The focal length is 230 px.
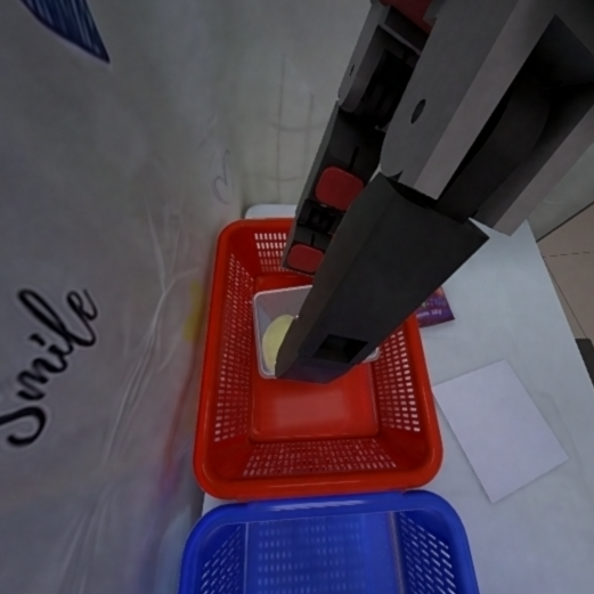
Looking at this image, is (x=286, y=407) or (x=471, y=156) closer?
(x=471, y=156)

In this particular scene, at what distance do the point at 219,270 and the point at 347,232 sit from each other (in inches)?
10.10

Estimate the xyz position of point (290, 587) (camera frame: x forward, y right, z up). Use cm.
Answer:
(25.1, -0.7, -36.0)

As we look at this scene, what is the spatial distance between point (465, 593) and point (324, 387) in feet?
0.80

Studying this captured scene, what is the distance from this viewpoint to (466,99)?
55 millimetres

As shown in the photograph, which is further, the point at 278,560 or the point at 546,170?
the point at 278,560

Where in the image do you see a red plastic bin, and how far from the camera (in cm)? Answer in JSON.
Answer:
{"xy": [271, 408], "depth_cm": 34.2}

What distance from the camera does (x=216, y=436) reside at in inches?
9.89

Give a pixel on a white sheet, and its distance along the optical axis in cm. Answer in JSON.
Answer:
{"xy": [488, 422], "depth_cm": 32.4}

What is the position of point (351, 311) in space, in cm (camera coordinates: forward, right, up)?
(10.2, 2.5, -0.7)

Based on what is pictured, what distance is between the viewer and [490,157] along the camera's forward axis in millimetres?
64

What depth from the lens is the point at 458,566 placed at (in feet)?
0.60

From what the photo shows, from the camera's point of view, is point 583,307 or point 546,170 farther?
point 583,307

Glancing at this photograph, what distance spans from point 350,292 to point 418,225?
0.110 feet

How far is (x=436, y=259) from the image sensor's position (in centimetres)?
8.3

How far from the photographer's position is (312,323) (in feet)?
0.37

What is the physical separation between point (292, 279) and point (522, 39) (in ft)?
1.29

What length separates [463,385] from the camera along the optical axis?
1.146 ft

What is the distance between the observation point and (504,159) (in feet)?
0.21
